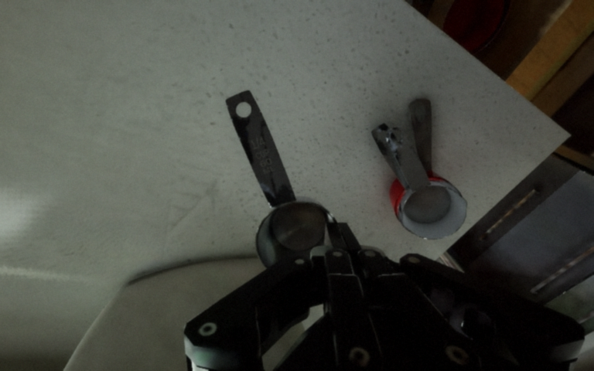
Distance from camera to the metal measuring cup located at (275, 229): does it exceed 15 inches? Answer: no
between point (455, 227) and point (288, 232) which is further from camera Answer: point (455, 227)
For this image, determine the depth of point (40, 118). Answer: approx. 7.7 inches
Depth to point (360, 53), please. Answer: approx. 8.3 inches
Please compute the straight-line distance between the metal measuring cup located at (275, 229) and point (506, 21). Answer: approx. 15.8 inches
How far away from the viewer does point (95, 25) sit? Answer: approx. 6.8 inches
